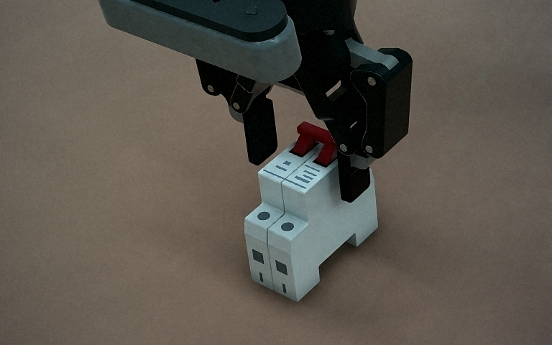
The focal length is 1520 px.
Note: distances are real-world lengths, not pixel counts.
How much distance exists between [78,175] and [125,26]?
0.257 metres

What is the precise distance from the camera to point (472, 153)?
0.997m

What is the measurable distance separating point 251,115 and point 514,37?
11.22 inches

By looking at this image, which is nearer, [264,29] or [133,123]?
[264,29]

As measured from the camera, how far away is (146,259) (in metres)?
0.947

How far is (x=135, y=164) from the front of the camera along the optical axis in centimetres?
102.4

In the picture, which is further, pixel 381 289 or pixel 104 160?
pixel 104 160

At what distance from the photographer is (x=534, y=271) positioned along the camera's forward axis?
2.963ft

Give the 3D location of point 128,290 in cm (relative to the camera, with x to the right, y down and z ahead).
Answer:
(-9.0, 7.2, 92.5)

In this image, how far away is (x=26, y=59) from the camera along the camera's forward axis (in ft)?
3.740

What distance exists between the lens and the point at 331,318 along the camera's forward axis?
889 millimetres

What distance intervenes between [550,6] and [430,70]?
4.63 inches

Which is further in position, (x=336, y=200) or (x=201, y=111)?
(x=201, y=111)

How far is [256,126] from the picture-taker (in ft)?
2.956

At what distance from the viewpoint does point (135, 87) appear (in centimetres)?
109.7

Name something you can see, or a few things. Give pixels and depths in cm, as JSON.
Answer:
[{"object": "white circuit breaker", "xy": [307, 237], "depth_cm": 88.5}]

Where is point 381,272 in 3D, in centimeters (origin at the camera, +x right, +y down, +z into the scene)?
(6.3, 6.0, 91.6)

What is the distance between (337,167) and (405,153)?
13.0 centimetres
